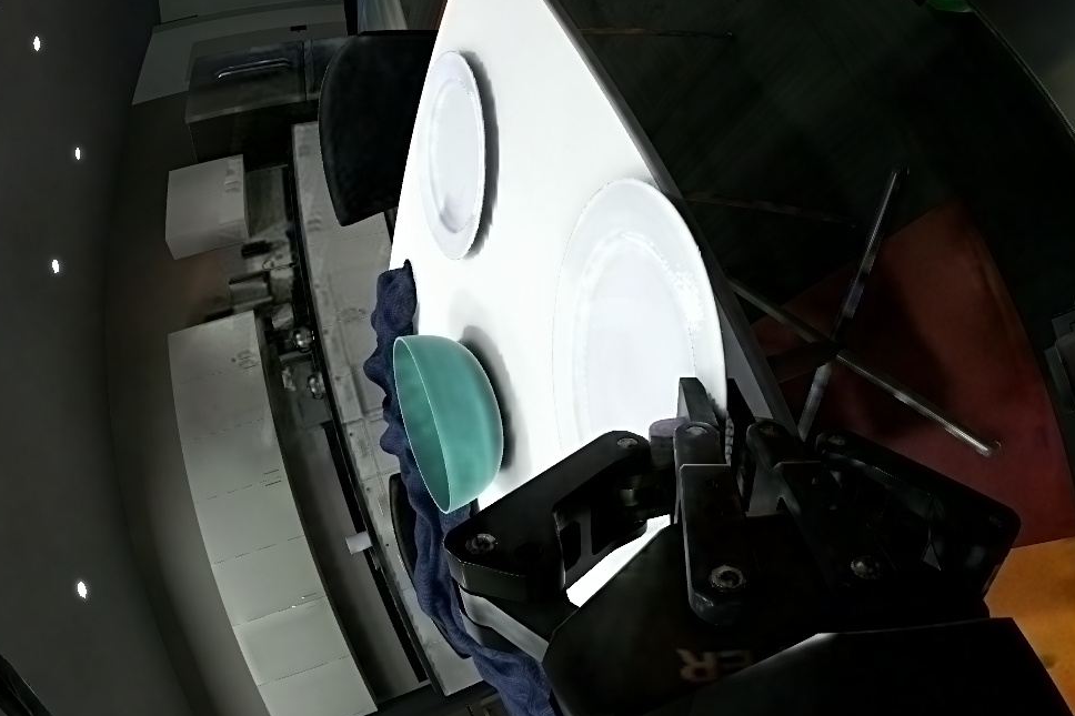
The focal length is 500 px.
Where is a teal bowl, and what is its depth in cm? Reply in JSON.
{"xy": [456, 436], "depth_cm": 38.5}
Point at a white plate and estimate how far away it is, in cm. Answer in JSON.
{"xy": [440, 180], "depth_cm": 43.3}
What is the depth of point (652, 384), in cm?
21.2
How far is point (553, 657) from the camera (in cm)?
7.3
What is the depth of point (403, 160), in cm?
83.3
